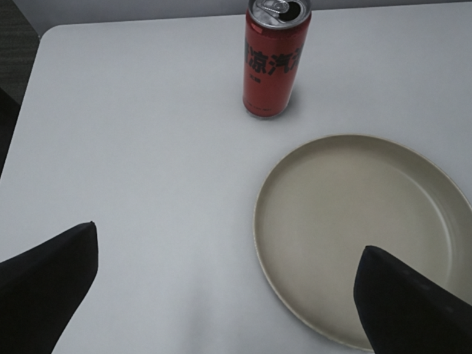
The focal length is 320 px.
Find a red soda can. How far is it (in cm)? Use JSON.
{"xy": [277, 23], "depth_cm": 27.0}
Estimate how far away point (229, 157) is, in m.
0.385
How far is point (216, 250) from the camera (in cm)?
34.5
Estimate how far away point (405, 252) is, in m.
0.320
